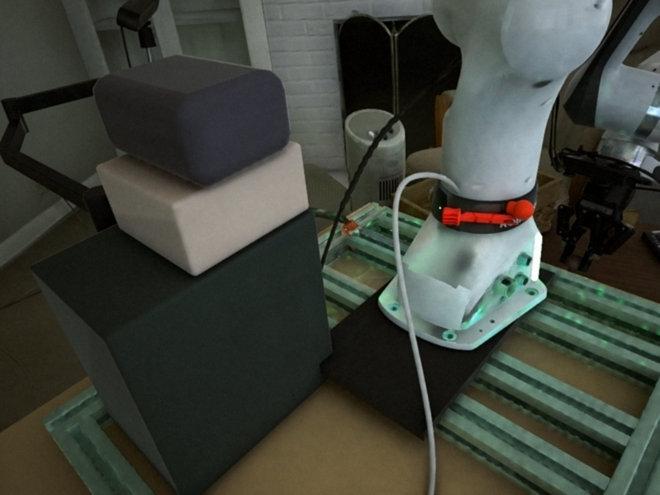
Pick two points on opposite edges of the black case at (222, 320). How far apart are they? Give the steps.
Actual size ≈ 24.8 cm
Endpoints: (96, 390), (321, 267)
Size in the image = √((321 − 96)² + (390 − 267)²) = 256 px
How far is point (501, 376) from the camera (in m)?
0.541
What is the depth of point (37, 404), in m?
1.580
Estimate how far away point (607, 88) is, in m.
0.730
